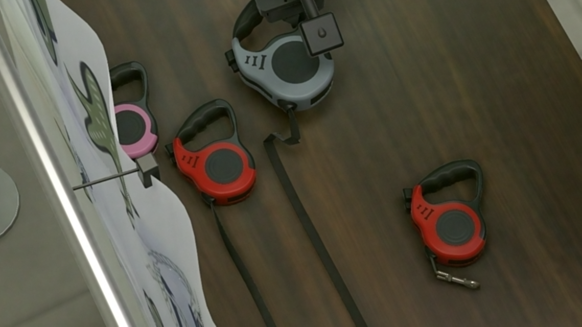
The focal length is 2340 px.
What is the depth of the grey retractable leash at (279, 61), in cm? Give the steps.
Actual size ≈ 13.6 cm
Edges: (233, 28), (326, 95)
Apparent size = √((326 - 233)² + (95 - 28)²) = 115 px
Depth = focal length × actual size / apparent size = 2340 × 13.6 / 115 = 276.7 cm
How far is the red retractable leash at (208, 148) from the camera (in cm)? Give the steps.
Actual size ≈ 12.1 cm
Edges: (191, 113), (235, 202)
Apparent size = √((235 - 191)² + (202 - 113)²) = 99 px
Depth = focal length × actual size / apparent size = 2340 × 12.1 / 99 = 286.0 cm
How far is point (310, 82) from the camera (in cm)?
271.7
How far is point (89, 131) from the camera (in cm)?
204.6
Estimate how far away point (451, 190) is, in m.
2.764
